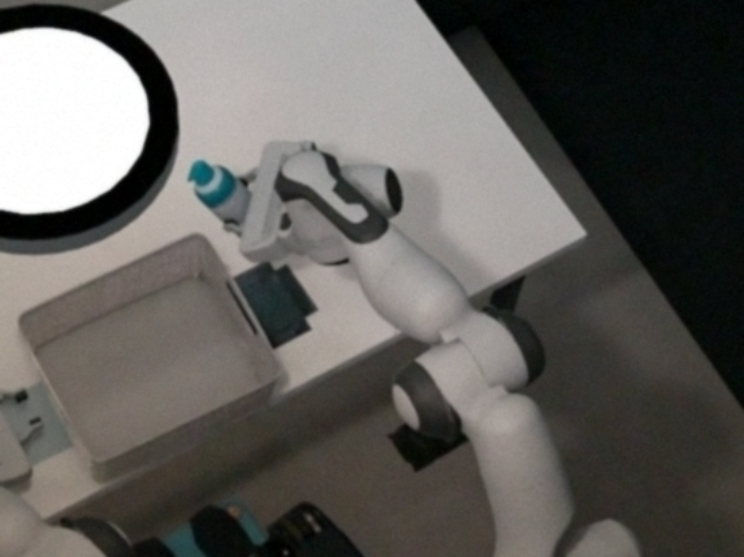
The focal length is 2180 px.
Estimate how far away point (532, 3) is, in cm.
489.6
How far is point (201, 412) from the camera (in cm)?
348.2
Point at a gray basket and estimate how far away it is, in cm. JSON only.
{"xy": [169, 364], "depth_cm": 352.1}
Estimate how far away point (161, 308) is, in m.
3.574
